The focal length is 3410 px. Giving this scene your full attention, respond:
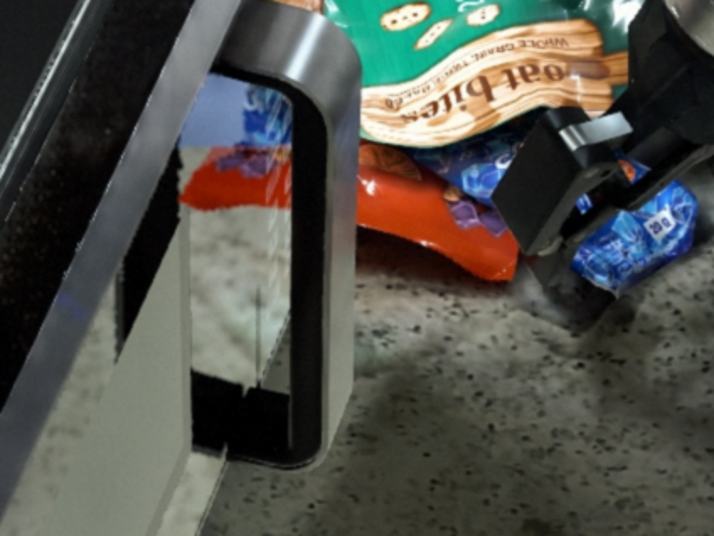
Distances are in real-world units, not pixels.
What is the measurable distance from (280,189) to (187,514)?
4.66 inches

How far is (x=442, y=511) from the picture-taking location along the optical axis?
125.5 cm

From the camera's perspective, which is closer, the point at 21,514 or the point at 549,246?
the point at 21,514

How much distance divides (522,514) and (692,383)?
3.64 inches

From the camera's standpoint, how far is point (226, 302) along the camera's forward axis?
1.143 metres

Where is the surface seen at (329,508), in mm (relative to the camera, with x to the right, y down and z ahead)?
(-10, 88, 1255)

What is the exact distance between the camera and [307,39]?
1.056 meters

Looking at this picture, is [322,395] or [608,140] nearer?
[322,395]

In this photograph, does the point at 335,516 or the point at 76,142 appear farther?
the point at 335,516

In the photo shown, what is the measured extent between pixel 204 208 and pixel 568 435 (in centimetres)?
25.3

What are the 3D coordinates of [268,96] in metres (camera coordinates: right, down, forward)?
(-0.029, -0.057, 1.134)

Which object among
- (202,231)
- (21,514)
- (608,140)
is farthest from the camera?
(608,140)

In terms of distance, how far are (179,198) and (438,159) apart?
1.025ft

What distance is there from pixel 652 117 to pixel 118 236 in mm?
304

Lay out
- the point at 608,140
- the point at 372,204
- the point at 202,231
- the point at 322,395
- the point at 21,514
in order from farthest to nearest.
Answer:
the point at 372,204
the point at 608,140
the point at 322,395
the point at 202,231
the point at 21,514

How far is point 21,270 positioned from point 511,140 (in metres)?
0.422

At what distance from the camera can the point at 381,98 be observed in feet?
4.449

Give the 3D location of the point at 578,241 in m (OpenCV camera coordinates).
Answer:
(0.083, -0.010, 1.276)

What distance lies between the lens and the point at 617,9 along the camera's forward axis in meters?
1.362

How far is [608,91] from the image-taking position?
53.07 inches

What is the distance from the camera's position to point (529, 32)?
4.453 ft

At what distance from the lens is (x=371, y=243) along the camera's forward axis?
1342 millimetres

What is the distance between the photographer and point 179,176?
1.033 metres
